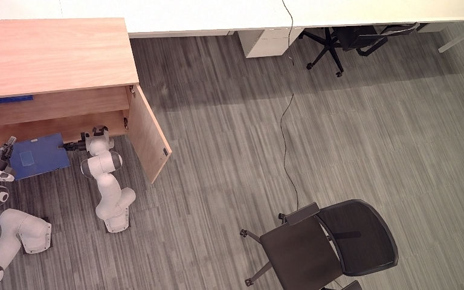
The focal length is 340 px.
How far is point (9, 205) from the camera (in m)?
2.20
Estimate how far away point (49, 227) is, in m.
2.23
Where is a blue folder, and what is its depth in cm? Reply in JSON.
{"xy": [38, 148], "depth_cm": 217.3}
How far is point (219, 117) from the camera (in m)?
2.93
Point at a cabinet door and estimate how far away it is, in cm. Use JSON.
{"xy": [155, 141], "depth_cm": 193.5}
